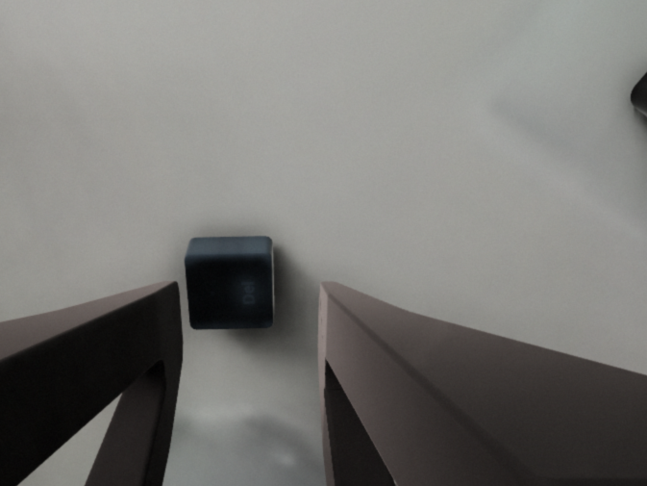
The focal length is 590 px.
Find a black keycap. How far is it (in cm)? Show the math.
Location: (242, 264)
Endpoints: (228, 236), (230, 329)
Apparent size = √((230 − 228)² + (329 − 236)²) = 93 px
Actual size ≈ 1.7 cm
Distance from the camera = focal length × actual size ÷ apparent size = 590 × 1.7 ÷ 93 = 10.8 cm
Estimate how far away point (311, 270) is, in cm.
11.7
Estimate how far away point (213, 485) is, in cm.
13.7
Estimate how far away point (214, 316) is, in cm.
10.9
